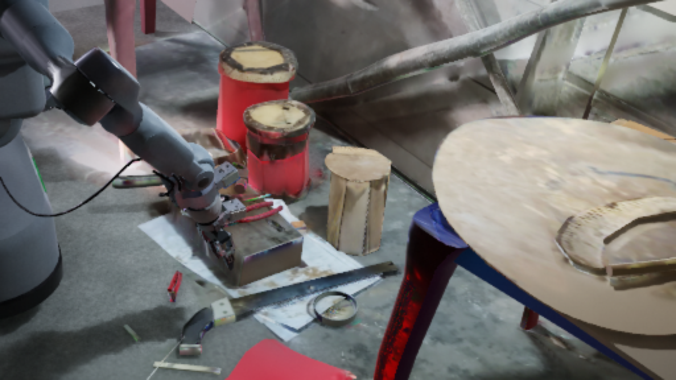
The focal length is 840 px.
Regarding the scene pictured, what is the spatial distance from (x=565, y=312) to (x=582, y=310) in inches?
1.02

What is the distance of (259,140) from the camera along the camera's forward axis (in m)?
2.243

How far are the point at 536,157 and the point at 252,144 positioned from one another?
38.28 inches

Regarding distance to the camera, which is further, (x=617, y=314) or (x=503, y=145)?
(x=503, y=145)

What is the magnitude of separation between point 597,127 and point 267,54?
1.173 m

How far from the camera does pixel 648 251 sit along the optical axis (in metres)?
1.284

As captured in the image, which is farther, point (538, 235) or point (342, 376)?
point (342, 376)

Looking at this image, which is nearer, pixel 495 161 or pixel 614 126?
pixel 495 161

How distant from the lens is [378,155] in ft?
7.087

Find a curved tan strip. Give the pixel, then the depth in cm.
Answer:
(609, 221), 133.6 cm

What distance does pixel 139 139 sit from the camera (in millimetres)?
1452

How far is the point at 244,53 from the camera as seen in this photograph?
8.188ft

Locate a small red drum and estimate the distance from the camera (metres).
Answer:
(270, 143), 2.240 metres

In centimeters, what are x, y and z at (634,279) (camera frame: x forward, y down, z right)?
(122.7, 13.1, 43.4)

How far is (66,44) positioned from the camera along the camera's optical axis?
1409mm

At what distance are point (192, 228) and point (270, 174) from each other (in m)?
0.269

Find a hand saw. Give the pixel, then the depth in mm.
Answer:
(226, 309), 1933 mm

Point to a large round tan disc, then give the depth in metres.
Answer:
(479, 166), 1.470 metres

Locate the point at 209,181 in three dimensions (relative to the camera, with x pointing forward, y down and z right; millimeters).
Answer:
(1666, -17, -256)

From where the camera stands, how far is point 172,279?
203.2 cm

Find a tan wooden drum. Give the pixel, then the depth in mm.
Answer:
(355, 203), 2100 mm

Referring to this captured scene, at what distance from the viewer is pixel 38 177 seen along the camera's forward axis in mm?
1972
